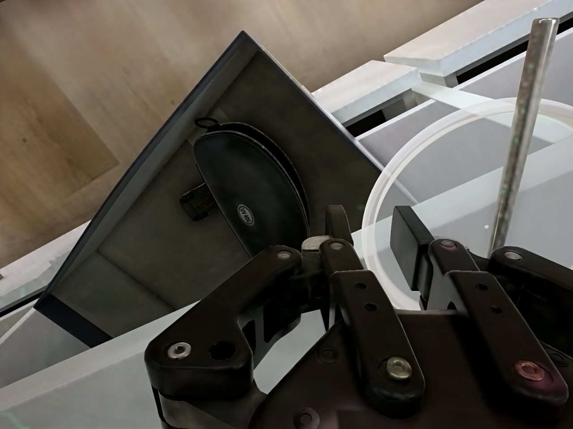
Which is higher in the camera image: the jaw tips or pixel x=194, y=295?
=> In the camera image, the jaw tips appear higher than pixel x=194, y=295.
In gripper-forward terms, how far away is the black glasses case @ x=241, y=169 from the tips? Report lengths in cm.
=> Approximately 14.0 centimetres.
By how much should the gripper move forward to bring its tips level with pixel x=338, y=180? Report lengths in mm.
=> 216 millimetres or so.
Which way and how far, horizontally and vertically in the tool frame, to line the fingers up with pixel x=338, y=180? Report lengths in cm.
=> Aligning the claw with pixel x=338, y=180 in the gripper frame takes 1.2 centimetres to the right and 5.1 centimetres down.
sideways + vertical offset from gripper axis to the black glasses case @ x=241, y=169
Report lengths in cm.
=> Move the gripper 7.9 centimetres to the left and 1.7 centimetres down.
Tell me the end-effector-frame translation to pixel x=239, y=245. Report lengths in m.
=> The TCP reaches pixel x=239, y=245 after a tool-frame translation of 0.099 metres to the left, 0.132 metres down and 0.214 metres forward.
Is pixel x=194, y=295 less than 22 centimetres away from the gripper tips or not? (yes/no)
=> No
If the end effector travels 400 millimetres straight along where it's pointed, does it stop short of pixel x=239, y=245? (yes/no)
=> No
